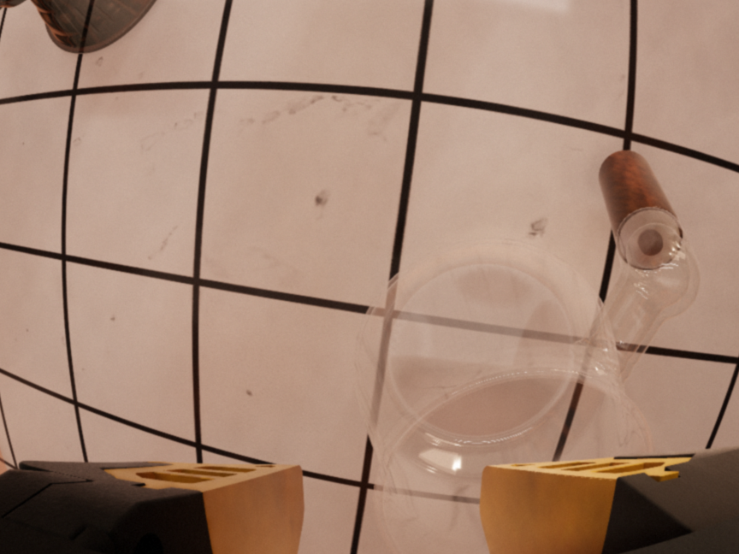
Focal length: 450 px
Q1. How far from the camera would you say the spot at (224, 35) is? (Unit: m)
A1. 0.193 metres.

Q2. Using depth, how far is the spot at (472, 122) from the spot at (273, 138)? (Unit: m)
A2. 0.091 metres.

Q3. Range to the spot at (83, 393)? (Unit: m)
A3. 0.246 metres.

Q4. Kindly provide the distance between the spot at (237, 519) and the spot at (83, 393). (Unit: m)
A4. 0.261 metres.

Q5. depth from camera for the spot at (237, 519)
(Unit: m)
A5. 0.053 metres.

Q6. the depth at the spot at (472, 122)? (Unit: m)
A6. 0.186 metres.

